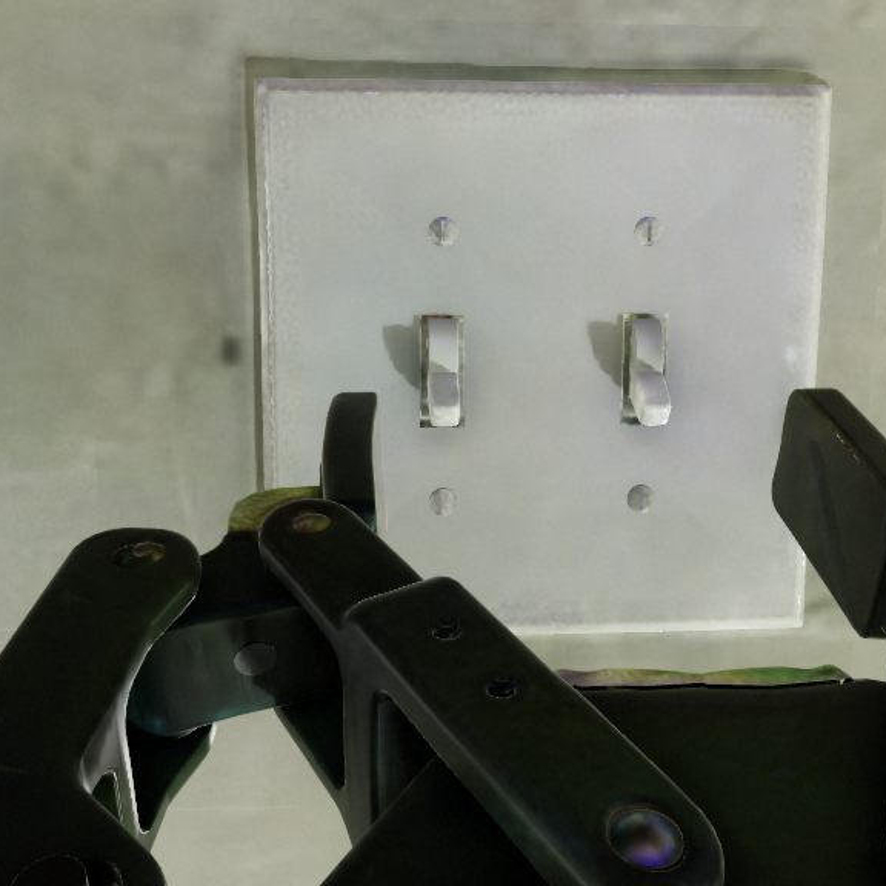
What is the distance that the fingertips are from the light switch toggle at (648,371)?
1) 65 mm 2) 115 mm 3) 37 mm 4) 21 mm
1) 65 mm
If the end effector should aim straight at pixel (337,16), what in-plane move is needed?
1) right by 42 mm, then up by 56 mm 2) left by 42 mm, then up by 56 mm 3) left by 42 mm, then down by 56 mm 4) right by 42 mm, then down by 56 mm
2) left by 42 mm, then up by 56 mm
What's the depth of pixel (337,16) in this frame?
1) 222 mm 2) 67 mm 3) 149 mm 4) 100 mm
1) 222 mm
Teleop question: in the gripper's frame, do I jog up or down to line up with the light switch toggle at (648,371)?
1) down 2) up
1) down
